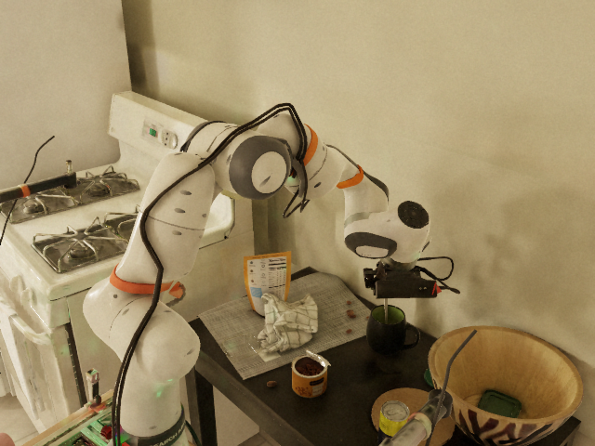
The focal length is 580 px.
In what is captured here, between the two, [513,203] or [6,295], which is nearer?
[513,203]

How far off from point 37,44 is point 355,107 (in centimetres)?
116.1

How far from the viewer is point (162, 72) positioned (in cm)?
230.0

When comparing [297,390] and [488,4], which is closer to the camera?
[488,4]

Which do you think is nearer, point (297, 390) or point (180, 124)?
point (297, 390)

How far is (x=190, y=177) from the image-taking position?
0.906m

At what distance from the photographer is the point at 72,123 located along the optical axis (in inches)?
84.70

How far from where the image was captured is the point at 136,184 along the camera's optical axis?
2117mm

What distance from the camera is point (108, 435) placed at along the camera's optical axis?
1.032 m

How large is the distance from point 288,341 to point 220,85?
0.964 meters

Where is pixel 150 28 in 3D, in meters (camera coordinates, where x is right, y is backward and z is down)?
(-0.574, -2.274, -0.759)

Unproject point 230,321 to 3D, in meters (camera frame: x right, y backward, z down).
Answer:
(-0.188, -1.630, 0.276)

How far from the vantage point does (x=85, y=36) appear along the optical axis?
208.0 centimetres

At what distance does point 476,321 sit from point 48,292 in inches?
42.28

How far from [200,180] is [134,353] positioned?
285mm

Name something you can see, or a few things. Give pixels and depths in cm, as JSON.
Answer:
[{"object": "checked white cloth", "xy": [286, 318], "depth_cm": 153.9}, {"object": "orange food pouch", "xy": [259, 278], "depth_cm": 160.8}, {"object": "clear container", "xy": [248, 344], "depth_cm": 153.1}, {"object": "cup", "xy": [379, 333], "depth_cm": 145.6}, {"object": "food tub", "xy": [301, 388], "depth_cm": 135.8}]

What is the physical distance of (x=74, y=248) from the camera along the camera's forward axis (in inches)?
64.86

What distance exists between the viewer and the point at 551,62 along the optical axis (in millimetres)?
1127
